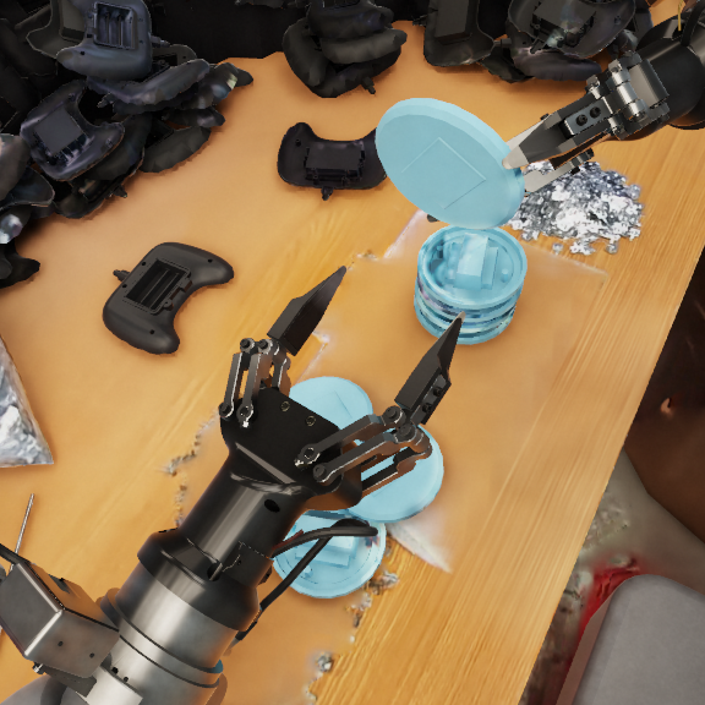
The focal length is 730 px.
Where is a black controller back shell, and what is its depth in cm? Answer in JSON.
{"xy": [137, 306], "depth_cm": 67.5}
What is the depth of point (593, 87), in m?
0.375
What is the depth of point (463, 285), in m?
0.597
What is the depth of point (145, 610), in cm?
34.4
